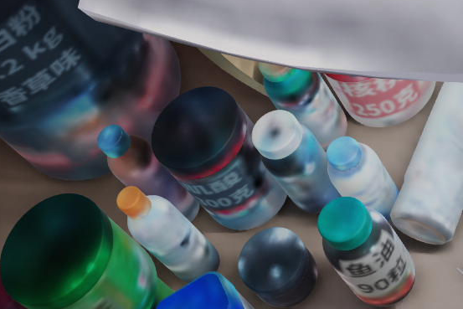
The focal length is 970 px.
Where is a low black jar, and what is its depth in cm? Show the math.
Pixel: (277, 271)
Endpoints: (249, 238), (308, 297)
Size in the image = sqrt((308 - 249)^2 + (297 - 238)^2) = 83 px
Actual size: about 6.9 cm
Distance = focal length * actual size / size in the image = 970 * 6.9 / 83 = 80.6 cm
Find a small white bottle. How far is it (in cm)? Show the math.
Pixel: (157, 217)
Endpoints: (149, 252), (183, 216)
Size in the image = sqrt((183 - 149)^2 + (252 - 216)^2) = 50 px
Actual size: about 4.3 cm
Distance = focal length * actual size / size in the image = 970 * 4.3 / 50 = 83.4 cm
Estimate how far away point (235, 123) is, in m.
0.81
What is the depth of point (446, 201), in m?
0.77
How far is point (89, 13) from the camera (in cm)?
43.2
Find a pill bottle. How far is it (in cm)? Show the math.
Pixel: (352, 248)
Endpoints: (337, 272), (393, 230)
Size in the image = sqrt((393 - 337)^2 + (272 - 230)^2) = 70 px
Actual size: about 5.4 cm
Distance = focal length * actual size / size in the image = 970 * 5.4 / 70 = 74.8 cm
